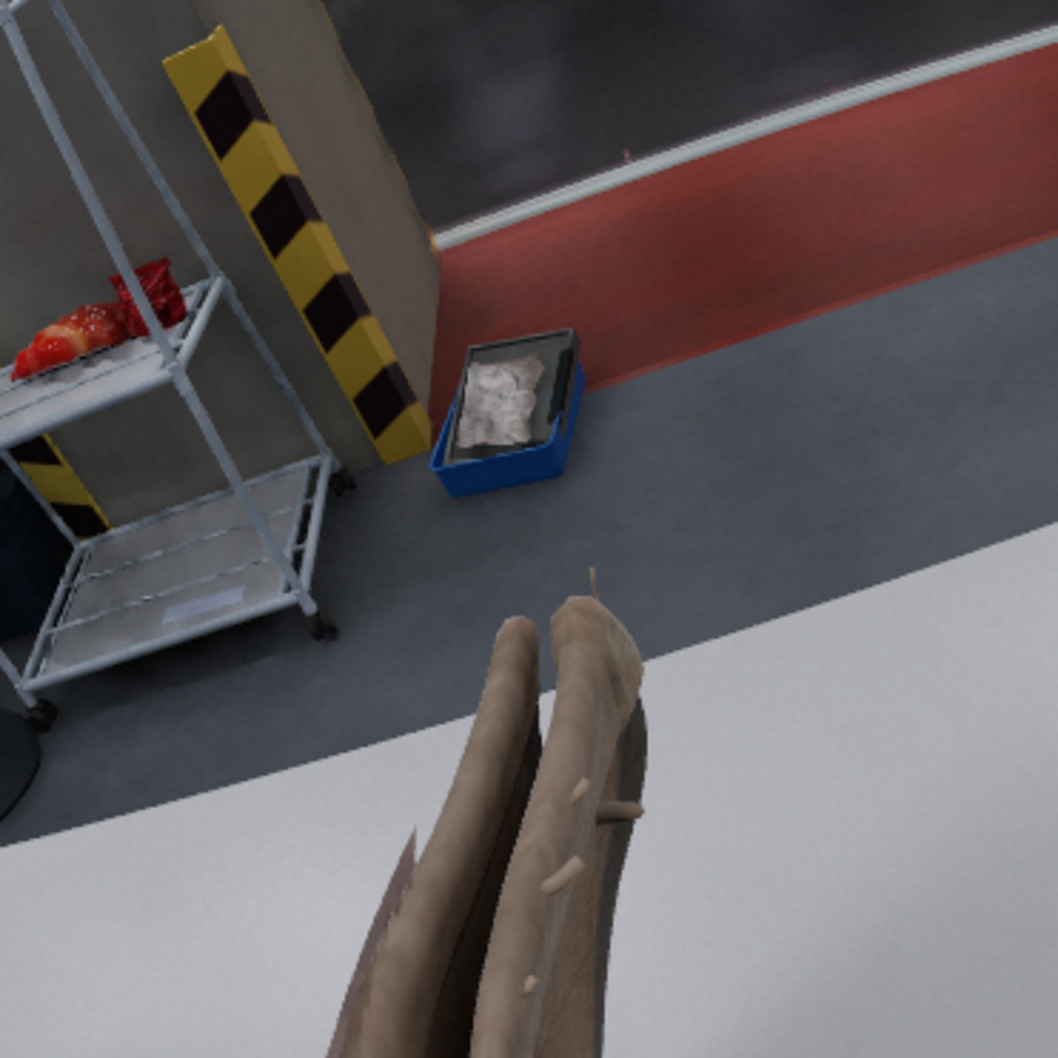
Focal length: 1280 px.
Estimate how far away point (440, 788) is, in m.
0.426
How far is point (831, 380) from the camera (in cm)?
192.8
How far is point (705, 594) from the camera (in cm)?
166.1
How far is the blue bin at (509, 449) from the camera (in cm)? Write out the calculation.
True span ≈ 23.6 cm
Edges: (442, 425), (581, 400)
Span in the image = √((581 − 442)² + (425 − 400)²) = 141 px
Distance = focal length × true span ÷ span in the image = 1280 × 23.6 ÷ 141 = 214.2 cm
